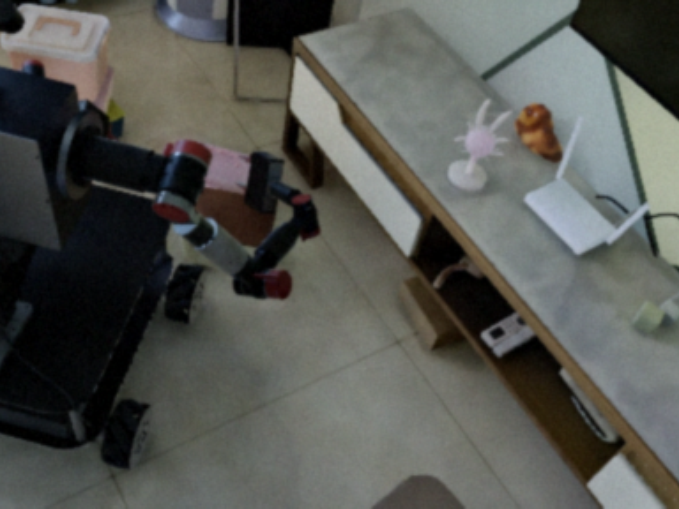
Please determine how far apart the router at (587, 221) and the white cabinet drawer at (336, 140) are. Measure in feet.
2.3 ft
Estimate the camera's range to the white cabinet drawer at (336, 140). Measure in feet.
6.9 ft
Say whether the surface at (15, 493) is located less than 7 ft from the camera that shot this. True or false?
true
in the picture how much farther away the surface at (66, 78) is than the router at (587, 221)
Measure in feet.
1.2 ft
